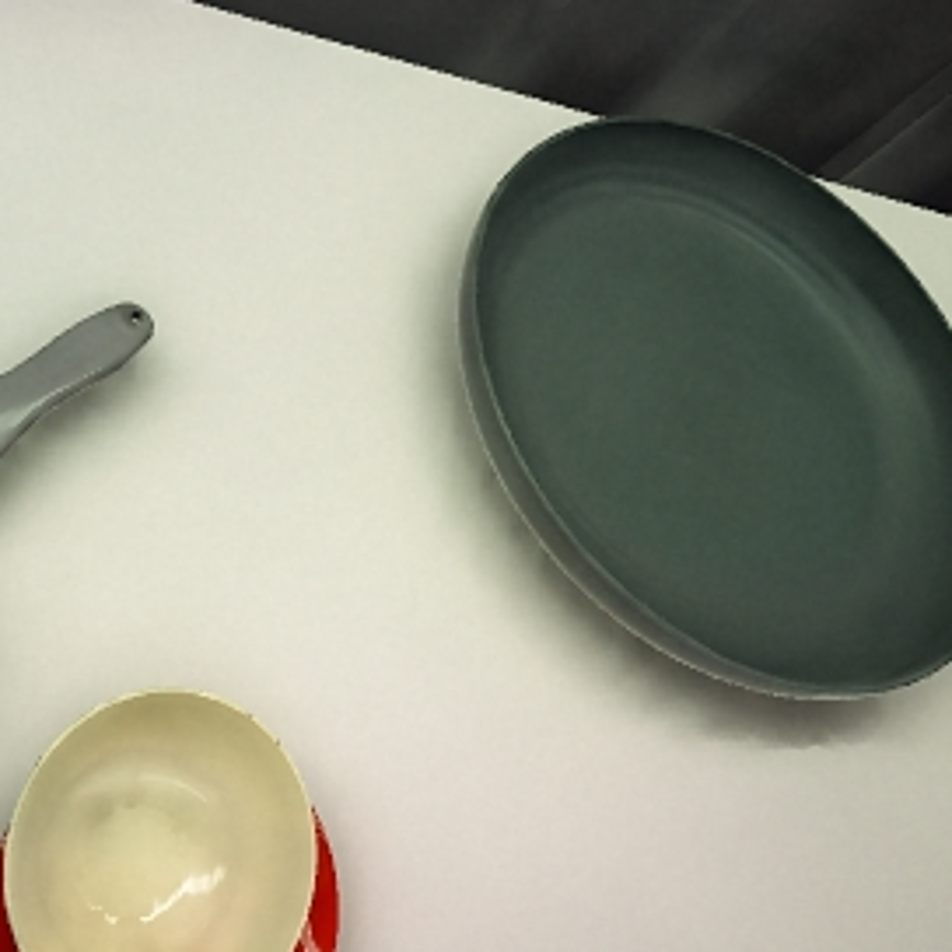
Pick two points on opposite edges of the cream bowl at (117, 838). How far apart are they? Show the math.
Real size ≈ 8.1 cm
Edge pixels: (7, 827), (314, 827)
Size in pixels = 314 - 7 = 307 px
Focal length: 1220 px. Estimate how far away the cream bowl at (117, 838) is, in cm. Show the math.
Depth = focal length · real size / size in pixels = 1220 · 8.1 / 307 = 32.2 cm
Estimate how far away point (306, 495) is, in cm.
42.0
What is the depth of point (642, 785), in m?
0.416
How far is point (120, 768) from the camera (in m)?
0.342
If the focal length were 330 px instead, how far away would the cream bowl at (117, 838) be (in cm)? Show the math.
Depth = focal length · real size / size in pixels = 330 · 8.1 / 307 = 8.7 cm
